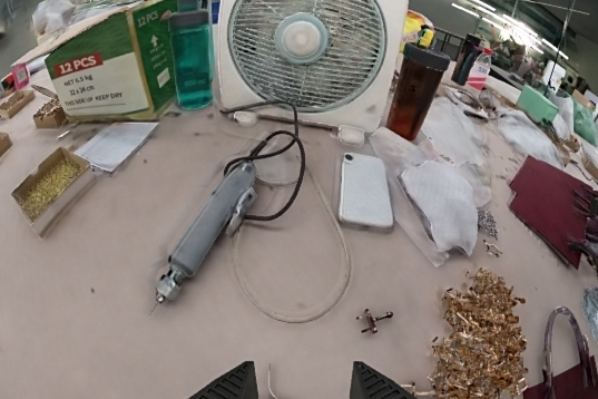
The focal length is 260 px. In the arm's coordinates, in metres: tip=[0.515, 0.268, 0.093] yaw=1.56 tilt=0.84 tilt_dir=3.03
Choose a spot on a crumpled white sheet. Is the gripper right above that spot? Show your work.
Crumpled white sheet: at (442, 221)
Where the gripper would land: (292, 387)
Gap right in the image ≈ 0.199 m
Gap up in the image ≈ 0.192 m
Image right, in the arm's axes = (cos(yaw), sin(yaw)) = (cos(1.56), sin(1.56)) = (0.011, 1.000)
Image up, in the arm's axes = (-sin(yaw), cos(yaw)) = (-1.000, 0.011)
Move = gap right × image right + gap up × image up = 0.199 × (0.011, 1.000) + 0.192 × (-1.000, 0.011) = (-0.190, 0.201) m
Goal = tip + move = (0.515, 0.268) + (-0.190, 0.201) = (0.325, 0.469) m
Length of the move = √((-0.190)² + 0.201²) = 0.277 m
Lined up (within 0.02 m)? 0.277 ≥ 0.02, so no
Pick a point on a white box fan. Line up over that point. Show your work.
White box fan: at (314, 47)
Where the gripper would land: (292, 387)
Gap right in the image ≈ 0.011 m
Gap up in the image ≈ 0.412 m
Image right, in the arm's axes = (cos(yaw), sin(yaw)) = (cos(1.56), sin(1.56)) = (0.011, 1.000)
Image up, in the arm's axes = (-sin(yaw), cos(yaw)) = (-1.000, 0.011)
Move = gap right × image right + gap up × image up = 0.011 × (0.011, 1.000) + 0.412 × (-1.000, 0.011) = (-0.412, 0.016) m
Goal = tip + move = (0.515, 0.268) + (-0.412, 0.016) = (0.103, 0.284) m
Length of the move = √((-0.412)² + 0.016²) = 0.412 m
Lined up already (within 0.02 m)? 0.412 ≥ 0.02, so no
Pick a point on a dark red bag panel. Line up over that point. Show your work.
Dark red bag panel: at (535, 396)
Where the gripper would land: (292, 387)
Gap right in the image ≈ 0.293 m
Gap up in the image ≈ -0.068 m
Image right, in the arm's axes = (cos(yaw), sin(yaw)) = (cos(1.56), sin(1.56)) = (0.011, 1.000)
Image up, in the arm's axes = (-sin(yaw), cos(yaw)) = (-1.000, 0.011)
Move = gap right × image right + gap up × image up = 0.293 × (0.011, 1.000) + (-0.068) × (-1.000, 0.011) = (0.071, 0.292) m
Goal = tip + move = (0.515, 0.268) + (0.071, 0.292) = (0.586, 0.560) m
Length of the move = √(0.071² + 0.292²) = 0.301 m
Lined up already (within 0.02 m)? 0.301 ≥ 0.02, so no
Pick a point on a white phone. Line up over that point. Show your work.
White phone: at (355, 191)
Where the gripper would land: (292, 387)
Gap right in the image ≈ 0.080 m
Gap up in the image ≈ 0.244 m
Image right, in the arm's axes = (cos(yaw), sin(yaw)) = (cos(1.56), sin(1.56)) = (0.011, 1.000)
Image up, in the arm's axes = (-sin(yaw), cos(yaw)) = (-1.000, 0.011)
Move = gap right × image right + gap up × image up = 0.080 × (0.011, 1.000) + 0.244 × (-1.000, 0.011) = (-0.243, 0.083) m
Goal = tip + move = (0.515, 0.268) + (-0.243, 0.083) = (0.272, 0.351) m
Length of the move = √((-0.243)² + 0.083²) = 0.257 m
Lined up already (within 0.02 m)? 0.257 ≥ 0.02, so no
